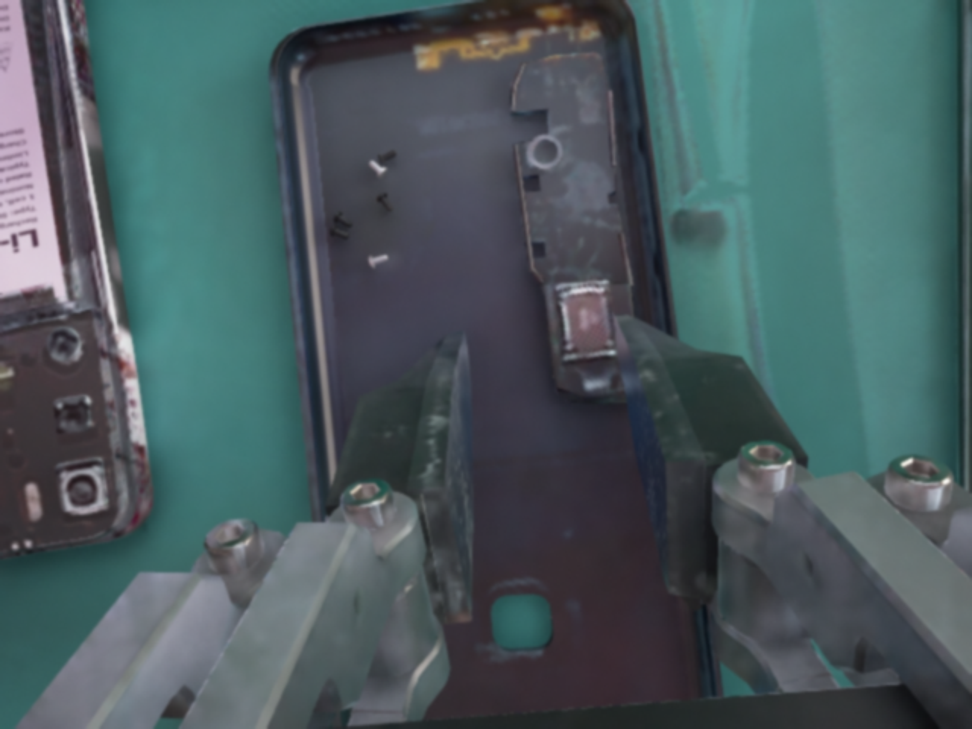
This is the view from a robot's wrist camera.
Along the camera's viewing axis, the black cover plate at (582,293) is 15 cm out.
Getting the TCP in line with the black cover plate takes 1 cm right and 0 cm up.
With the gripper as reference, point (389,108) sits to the left.
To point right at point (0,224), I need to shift 11 cm left and 1 cm up.
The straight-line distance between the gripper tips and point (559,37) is 7 cm.
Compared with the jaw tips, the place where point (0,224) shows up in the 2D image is higher.
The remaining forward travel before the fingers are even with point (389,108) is 4 cm.
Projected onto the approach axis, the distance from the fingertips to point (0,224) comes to 3 cm.
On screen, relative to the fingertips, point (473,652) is lower.
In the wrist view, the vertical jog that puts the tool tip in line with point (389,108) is 4 cm up.
